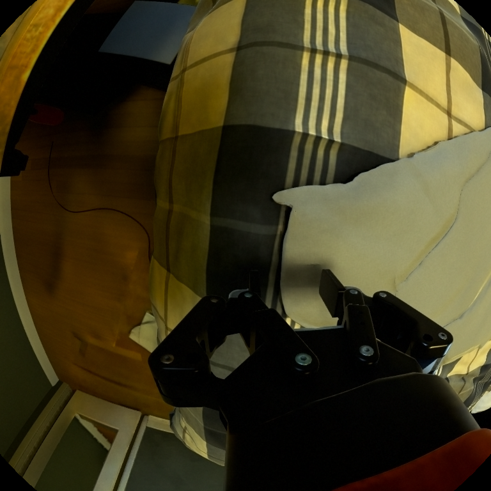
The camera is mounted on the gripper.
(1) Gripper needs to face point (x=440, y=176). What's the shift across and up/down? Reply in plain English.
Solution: 15.3 cm right and 9.4 cm up in the end effector's frame.
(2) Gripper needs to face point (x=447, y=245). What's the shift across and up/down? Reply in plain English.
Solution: 18.0 cm right and 2.6 cm up in the end effector's frame.
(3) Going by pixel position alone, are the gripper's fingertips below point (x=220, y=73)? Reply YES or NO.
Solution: YES.
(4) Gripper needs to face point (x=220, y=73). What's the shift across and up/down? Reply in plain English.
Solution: 5.7 cm left and 17.3 cm up in the end effector's frame.
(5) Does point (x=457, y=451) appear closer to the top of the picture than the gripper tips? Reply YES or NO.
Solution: NO.
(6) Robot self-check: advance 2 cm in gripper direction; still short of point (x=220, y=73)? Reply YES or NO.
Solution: YES.
